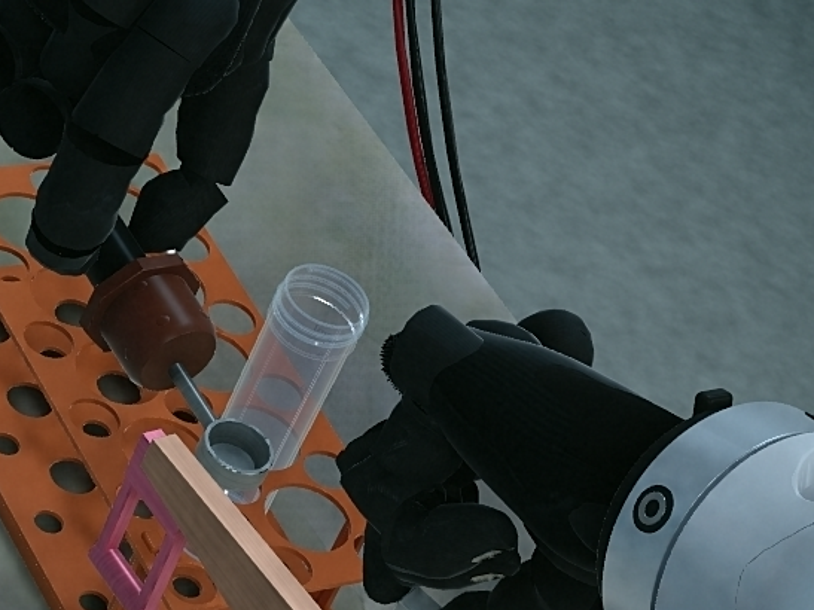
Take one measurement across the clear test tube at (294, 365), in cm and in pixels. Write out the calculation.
Physical span ≈ 2.9 cm
Opposite edges: (254, 345), (333, 384)
Span in the image = sqrt((333 - 254)^2 + (384 - 345)^2) = 88 px
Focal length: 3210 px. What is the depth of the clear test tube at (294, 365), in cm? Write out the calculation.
Depth = focal length * physical span / span in the image = 3210 * 2.9 / 88 = 105.8 cm
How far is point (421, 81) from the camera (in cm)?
142.8
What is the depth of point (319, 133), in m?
1.31
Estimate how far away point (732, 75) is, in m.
2.86
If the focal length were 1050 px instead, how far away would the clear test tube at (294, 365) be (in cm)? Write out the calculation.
Depth = focal length * physical span / span in the image = 1050 * 2.9 / 88 = 34.6 cm
